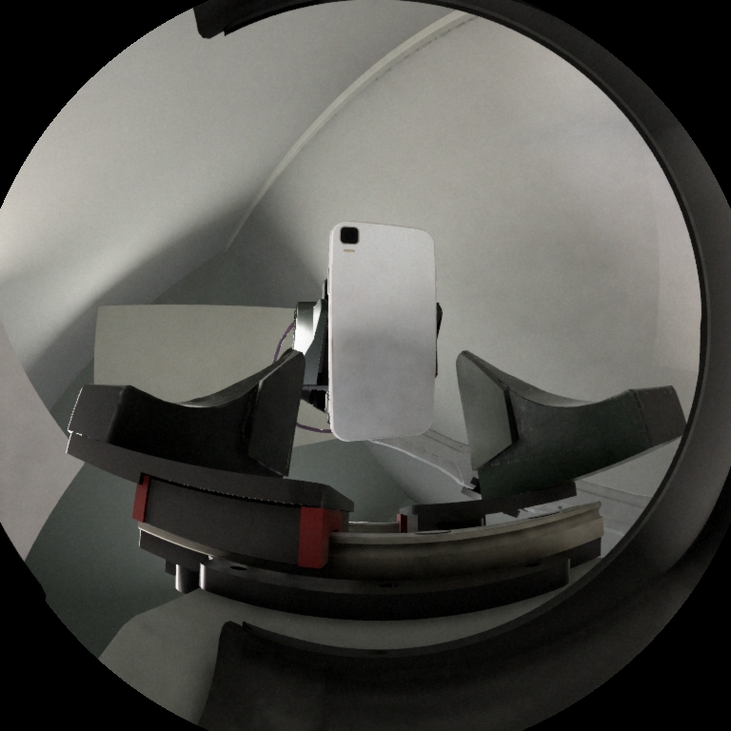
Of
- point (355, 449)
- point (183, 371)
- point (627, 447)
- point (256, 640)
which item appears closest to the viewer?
point (256, 640)

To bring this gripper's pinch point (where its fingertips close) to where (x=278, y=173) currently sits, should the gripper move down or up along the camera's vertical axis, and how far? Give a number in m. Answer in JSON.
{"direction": "up", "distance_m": 0.480}

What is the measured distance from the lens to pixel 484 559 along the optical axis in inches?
1.13

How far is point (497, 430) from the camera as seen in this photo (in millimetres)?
94

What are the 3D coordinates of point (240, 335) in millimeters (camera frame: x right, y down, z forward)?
(-339, -81, 686)

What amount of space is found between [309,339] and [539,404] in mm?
159

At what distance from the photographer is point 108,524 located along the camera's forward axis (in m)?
0.872

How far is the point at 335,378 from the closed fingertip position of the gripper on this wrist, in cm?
4.4

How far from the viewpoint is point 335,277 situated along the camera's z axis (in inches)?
6.56

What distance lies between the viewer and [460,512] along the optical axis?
2.74 inches

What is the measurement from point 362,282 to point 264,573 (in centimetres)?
16.5

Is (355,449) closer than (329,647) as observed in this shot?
No

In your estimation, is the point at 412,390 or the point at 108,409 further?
the point at 412,390

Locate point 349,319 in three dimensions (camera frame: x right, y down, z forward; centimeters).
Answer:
(-1.0, -2.9, 17.2)

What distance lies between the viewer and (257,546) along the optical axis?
2.7 centimetres

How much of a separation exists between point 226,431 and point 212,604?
6.2 centimetres

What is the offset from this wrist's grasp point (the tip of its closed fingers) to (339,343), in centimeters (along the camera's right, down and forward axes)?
(-2.4, -0.5, 2.8)

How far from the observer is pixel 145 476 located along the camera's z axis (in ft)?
0.100

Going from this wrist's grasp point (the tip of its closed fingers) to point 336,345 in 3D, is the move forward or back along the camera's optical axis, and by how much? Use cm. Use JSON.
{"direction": "forward", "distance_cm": 2.8}

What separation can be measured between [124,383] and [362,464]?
173.0 centimetres

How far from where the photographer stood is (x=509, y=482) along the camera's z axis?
0.086 m

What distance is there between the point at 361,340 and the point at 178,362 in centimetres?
61.2

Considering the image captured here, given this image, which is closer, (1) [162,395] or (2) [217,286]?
(1) [162,395]

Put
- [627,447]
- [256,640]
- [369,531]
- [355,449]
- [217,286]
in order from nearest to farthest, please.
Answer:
[256,640], [627,447], [369,531], [217,286], [355,449]

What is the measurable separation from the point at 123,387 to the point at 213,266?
4.767 feet

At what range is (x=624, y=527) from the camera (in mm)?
157

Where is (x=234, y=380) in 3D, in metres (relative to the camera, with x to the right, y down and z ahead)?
(-0.342, 0.039, 0.660)
